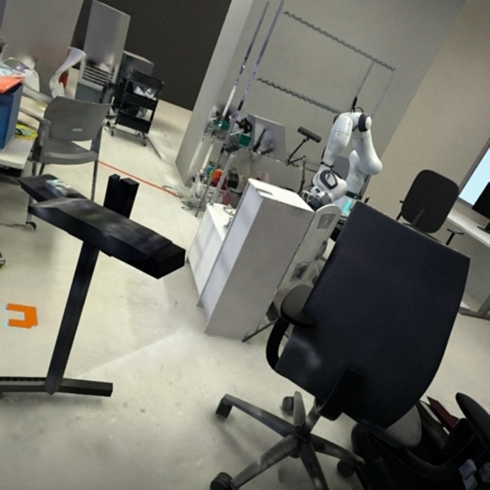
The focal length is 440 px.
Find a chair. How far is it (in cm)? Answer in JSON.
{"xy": [397, 316], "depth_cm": 128.4}
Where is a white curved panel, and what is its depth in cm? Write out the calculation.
Position in the image: (311, 247)
Opposite edges: (292, 286), (333, 204)
Size in the image = √((333 − 292)² + (286 − 204)²) = 92 px
Real size ≈ 51.3 cm
Distance = focal length × real size ÷ size in the image = 440 × 51.3 ÷ 92 = 245.3 cm
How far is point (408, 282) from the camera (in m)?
1.248
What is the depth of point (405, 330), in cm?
129.5
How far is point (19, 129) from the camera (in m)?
2.272
